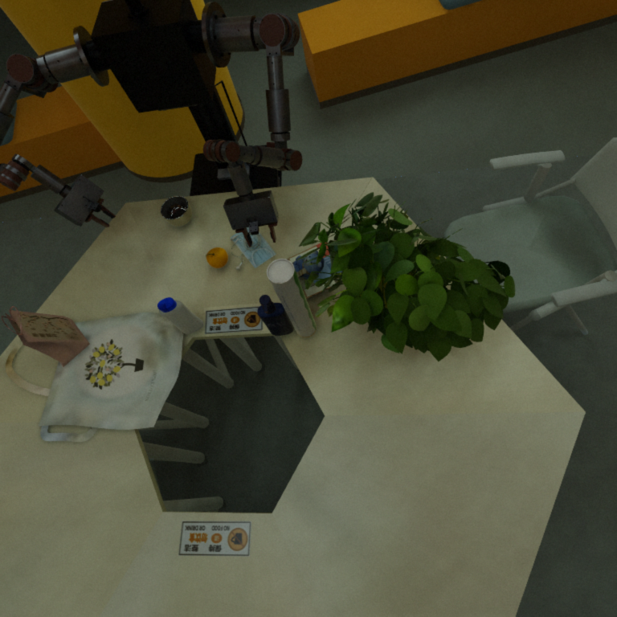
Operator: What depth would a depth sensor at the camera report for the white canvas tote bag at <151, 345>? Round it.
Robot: The depth is 1.3 m.
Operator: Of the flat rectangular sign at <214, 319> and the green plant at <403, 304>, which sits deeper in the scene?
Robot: The flat rectangular sign is further.
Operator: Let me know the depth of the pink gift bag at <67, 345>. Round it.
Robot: Around 1.3 m.
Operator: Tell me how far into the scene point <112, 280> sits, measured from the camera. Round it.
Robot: Looks like 1.5 m.
